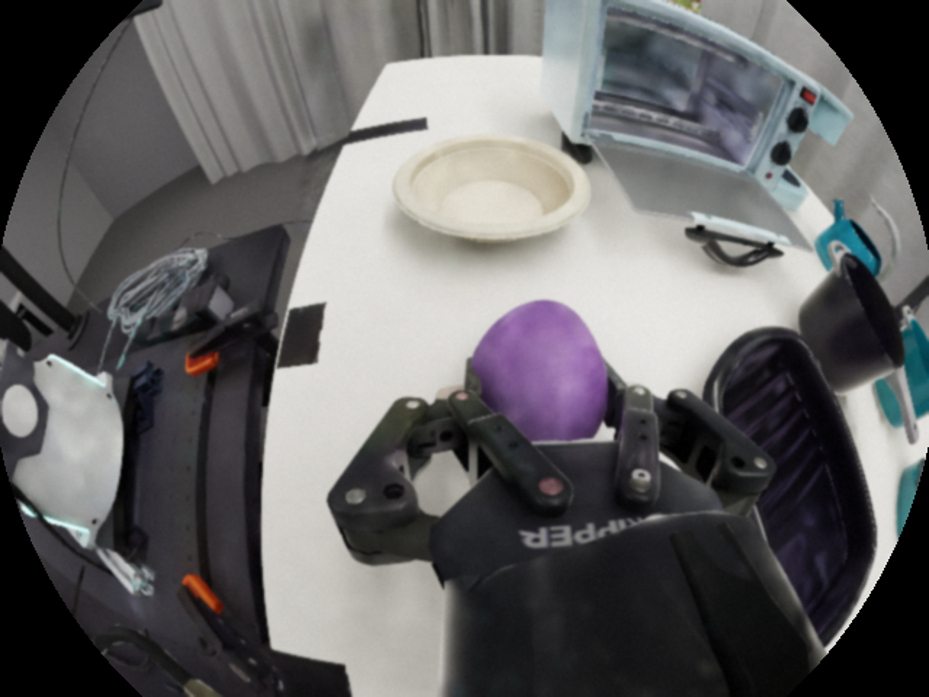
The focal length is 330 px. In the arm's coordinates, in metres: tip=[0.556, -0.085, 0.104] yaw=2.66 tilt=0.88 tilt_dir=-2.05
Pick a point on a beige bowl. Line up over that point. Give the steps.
Beige bowl: at (498, 185)
Going straight down, the gripper lands at: (528, 383)
Gap right in the picture ≈ -0.008 m
Gap up in the picture ≈ 0.197 m
Picture right, in the arm's axes = (cos(yaw), sin(yaw)) = (cos(2.66), sin(2.66)) = (-0.886, 0.463)
Picture up, in the arm's axes = (-sin(yaw), cos(yaw)) = (-0.463, -0.886)
Move = gap right · picture right + gap up · picture up = -0.008 · (-0.886, 0.463) + 0.197 · (-0.463, -0.886) = (-0.084, -0.178) m
Target = tip + move = (0.556, -0.085) + (-0.084, -0.178) = (0.472, -0.263) m
Distance to move = √((-0.084)² + (-0.178)²) = 0.197 m
Lined up already (within 0.02 m)? 0.197 ≥ 0.02, so no
